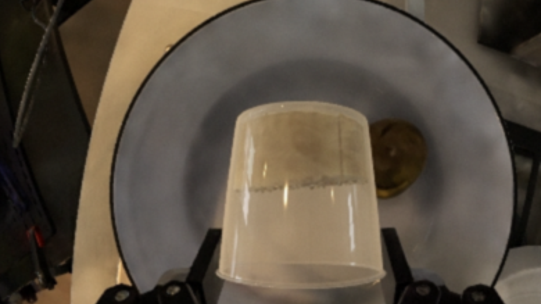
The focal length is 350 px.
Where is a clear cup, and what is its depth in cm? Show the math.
Location: (312, 226)
Edge pixels: (301, 101), (301, 288)
Size in the image = 288 − 101 = 187 px
Physical size ≈ 6.4 cm
Depth = focal length × physical size ÷ size in the image = 350 × 6.4 ÷ 187 = 12.0 cm
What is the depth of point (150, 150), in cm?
21.6
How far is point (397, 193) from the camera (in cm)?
25.2
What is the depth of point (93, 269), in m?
0.34
